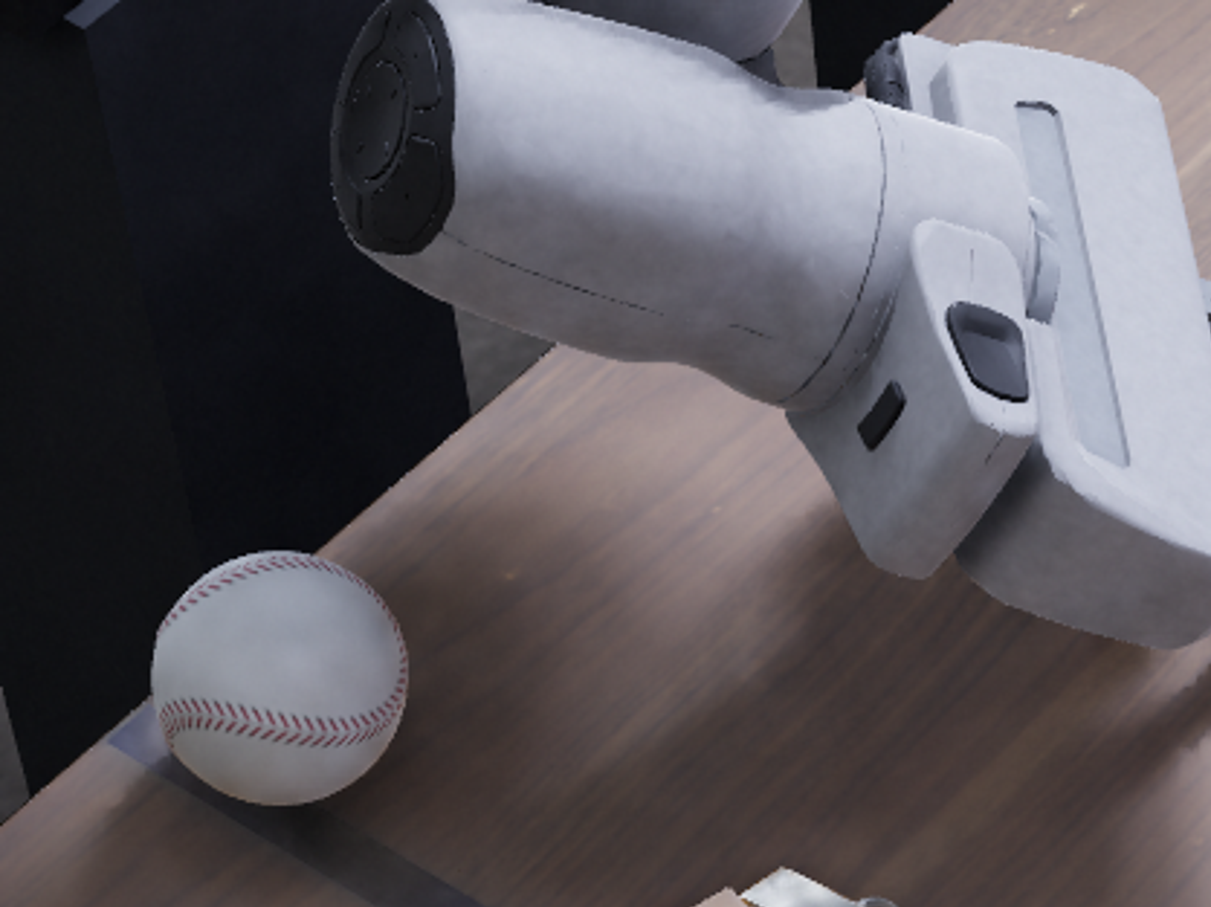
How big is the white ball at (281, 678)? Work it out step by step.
Physical size ≈ 7.2 cm
Endpoints: (150, 678), (408, 678)
Size in pixels = 408 - 150 = 258 px
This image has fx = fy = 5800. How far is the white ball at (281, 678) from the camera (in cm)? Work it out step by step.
Depth = focal length · physical size / size in pixels = 5800 · 7.2 / 258 = 161.9 cm
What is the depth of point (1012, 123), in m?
1.646
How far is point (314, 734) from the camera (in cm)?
161.2
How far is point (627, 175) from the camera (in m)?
1.521
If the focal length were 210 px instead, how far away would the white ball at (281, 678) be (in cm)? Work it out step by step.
Depth = focal length · physical size / size in pixels = 210 · 7.2 / 258 = 5.9 cm
